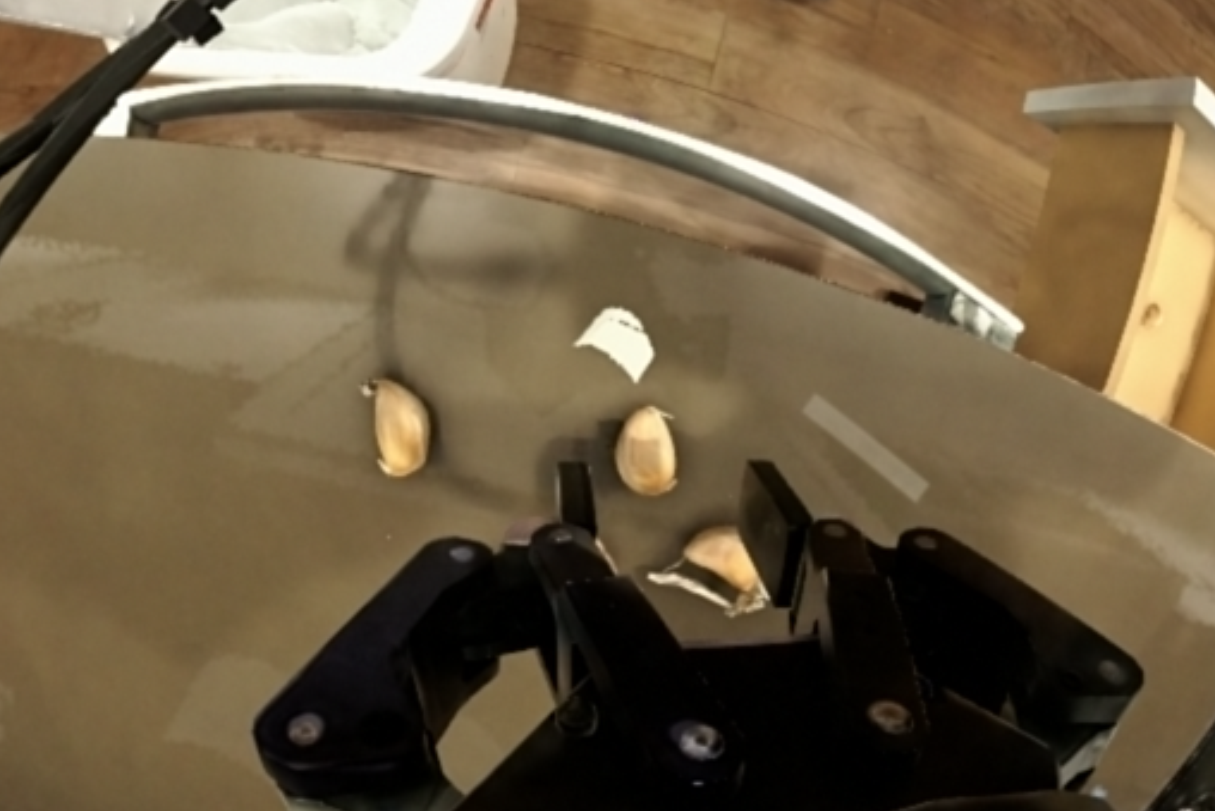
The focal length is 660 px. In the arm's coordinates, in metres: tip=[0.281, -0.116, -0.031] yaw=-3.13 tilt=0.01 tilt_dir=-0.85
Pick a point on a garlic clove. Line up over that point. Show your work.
Garlic clove: at (646, 453)
Going straight down, the gripper lands at: (644, 436)
Gap right in the picture ≈ 0.001 m
Gap up in the picture ≈ -0.005 m
Picture right, in the arm's axes = (cos(yaw), sin(yaw)) = (cos(-3.13), sin(-3.13)) = (-1.000, -0.012)
Picture up, in the arm's axes = (-sin(yaw), cos(yaw)) = (0.012, -1.000)
Move = gap right × picture right + gap up × picture up = 0.001 × (-1.000, -0.012) + (-0.005) × (0.012, -1.000) = (-0.001, 0.005) m
Goal = tip + move = (0.281, -0.116) + (-0.001, 0.005) = (0.280, -0.111) m
Distance to move = √((-0.001)² + 0.005²) = 0.005 m
Already lined up (within 0.02 m)? 0.005 < 0.02, so yes
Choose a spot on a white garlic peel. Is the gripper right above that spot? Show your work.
White garlic peel: at (639, 355)
Going straight down, the gripper lands at: (644, 436)
Gap right in the picture ≈ -0.001 m
Gap up in the picture ≈ 0.024 m
Picture right, in the arm's axes = (cos(yaw), sin(yaw)) = (cos(-3.13), sin(-3.13)) = (-1.000, -0.012)
Picture up, in the arm's axes = (-sin(yaw), cos(yaw)) = (0.012, -1.000)
Move = gap right × picture right + gap up × picture up = -0.001 × (-1.000, -0.012) + 0.024 × (0.012, -1.000) = (0.001, -0.024) m
Goal = tip + move = (0.281, -0.116) + (0.001, -0.024) = (0.282, -0.140) m
Distance to move = √(0.001² + (-0.024)²) = 0.024 m
Lined up (within 0.02 m)? 0.024 ≥ 0.02, so no
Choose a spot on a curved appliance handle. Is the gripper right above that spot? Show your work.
Curved appliance handle: at (759, 183)
Going straight down, the gripper lands at: (644, 436)
Gap right in the picture ≈ 0.067 m
Gap up in the picture ≈ 0.085 m
Picture right, in the arm's axes = (cos(yaw), sin(yaw)) = (cos(-3.13), sin(-3.13)) = (-1.000, -0.012)
Picture up, in the arm's axes = (-sin(yaw), cos(yaw)) = (0.012, -1.000)
Move = gap right × picture right + gap up × picture up = 0.067 × (-1.000, -0.012) + 0.085 × (0.012, -1.000) = (-0.066, -0.086) m
Goal = tip + move = (0.281, -0.116) + (-0.066, -0.086) = (0.215, -0.202) m
Distance to move = √((-0.066)² + (-0.086)²) = 0.108 m
Lined up (within 0.02 m)? 0.108 ≥ 0.02, so no
